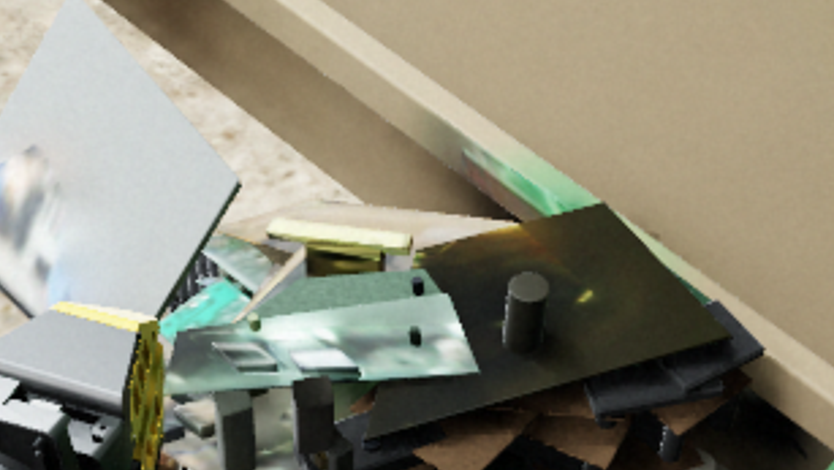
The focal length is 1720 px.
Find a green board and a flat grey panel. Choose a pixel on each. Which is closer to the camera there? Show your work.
Green board: at (349, 343), depth ~ 84.4 cm
Flat grey panel: at (58, 150), depth ~ 72.4 cm
Comparison: 72.4 < 84.4
Answer: flat grey panel
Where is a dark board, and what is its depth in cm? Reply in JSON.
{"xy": [623, 308], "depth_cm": 85.7}
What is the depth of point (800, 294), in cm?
87.8
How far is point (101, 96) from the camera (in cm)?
75.2
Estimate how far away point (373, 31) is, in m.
1.022
